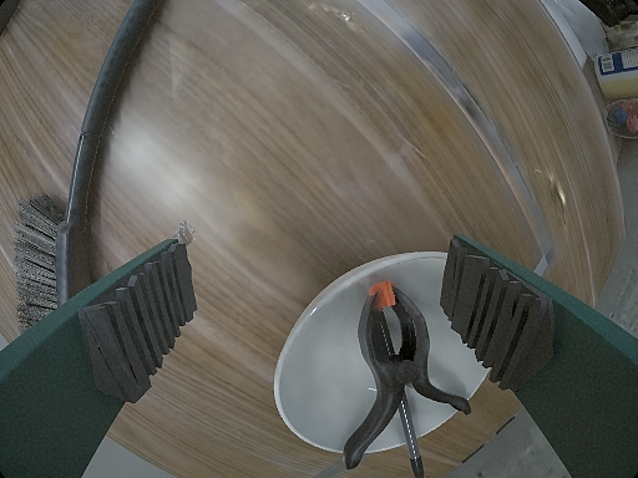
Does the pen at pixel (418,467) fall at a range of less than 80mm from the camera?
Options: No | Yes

No

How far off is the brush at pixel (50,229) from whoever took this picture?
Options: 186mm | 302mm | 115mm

115mm

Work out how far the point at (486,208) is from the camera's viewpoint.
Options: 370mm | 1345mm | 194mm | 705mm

194mm

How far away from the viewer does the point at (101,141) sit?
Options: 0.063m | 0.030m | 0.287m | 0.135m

0.135m

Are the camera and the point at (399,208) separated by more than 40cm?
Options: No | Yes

No

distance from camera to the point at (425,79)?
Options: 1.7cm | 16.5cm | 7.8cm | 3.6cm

16.5cm

